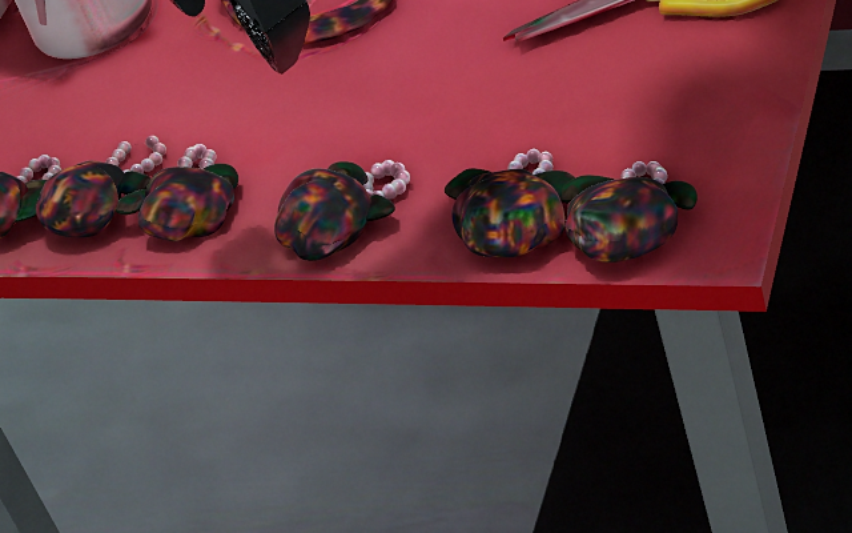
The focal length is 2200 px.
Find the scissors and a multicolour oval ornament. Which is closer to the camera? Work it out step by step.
Scissors: at (529, 28), depth: about 131.1 cm
Multicolour oval ornament: at (505, 217), depth: about 116.3 cm
Comparison: 116.3 < 131.1
Closer to the camera: multicolour oval ornament
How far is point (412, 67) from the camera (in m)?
1.33
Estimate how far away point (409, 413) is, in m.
2.14
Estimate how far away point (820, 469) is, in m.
1.58
